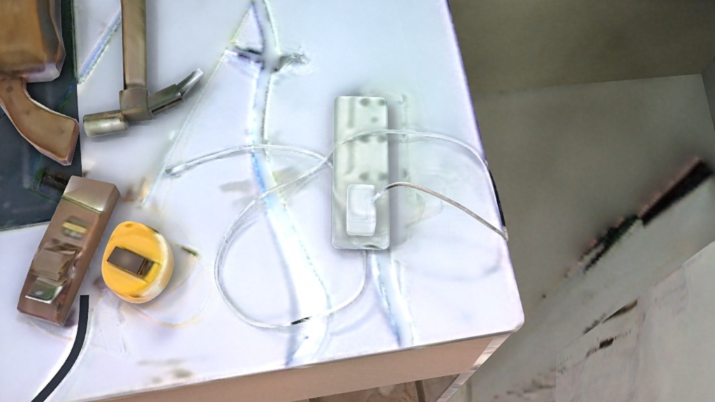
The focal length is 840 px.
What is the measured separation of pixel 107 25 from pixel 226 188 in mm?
217

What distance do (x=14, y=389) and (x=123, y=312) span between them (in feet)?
0.357

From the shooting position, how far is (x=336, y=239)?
74.4 cm

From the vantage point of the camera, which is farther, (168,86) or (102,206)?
(168,86)

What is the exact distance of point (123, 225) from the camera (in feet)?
2.404

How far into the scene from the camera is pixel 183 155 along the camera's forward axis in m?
0.790

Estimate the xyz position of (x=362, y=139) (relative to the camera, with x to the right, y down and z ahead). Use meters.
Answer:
(0.004, -0.057, 0.778)

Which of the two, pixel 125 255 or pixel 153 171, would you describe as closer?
pixel 125 255

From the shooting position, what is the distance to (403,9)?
2.793 ft

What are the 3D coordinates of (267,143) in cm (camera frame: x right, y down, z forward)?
(-8.5, -5.5, 79.6)

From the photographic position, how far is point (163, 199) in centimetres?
77.4

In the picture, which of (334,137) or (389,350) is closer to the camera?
(389,350)

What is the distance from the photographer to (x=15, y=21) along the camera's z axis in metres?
0.782

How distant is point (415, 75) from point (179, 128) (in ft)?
0.768

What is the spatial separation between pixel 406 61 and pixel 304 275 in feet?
0.788

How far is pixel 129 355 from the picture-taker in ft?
2.373

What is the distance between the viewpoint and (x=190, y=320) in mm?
735
